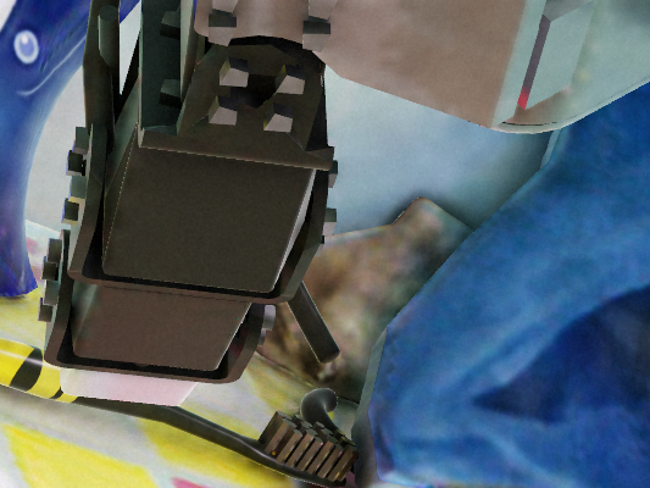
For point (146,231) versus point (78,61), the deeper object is point (78,61).
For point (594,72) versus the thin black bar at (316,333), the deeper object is the thin black bar at (316,333).
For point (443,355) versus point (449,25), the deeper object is point (443,355).
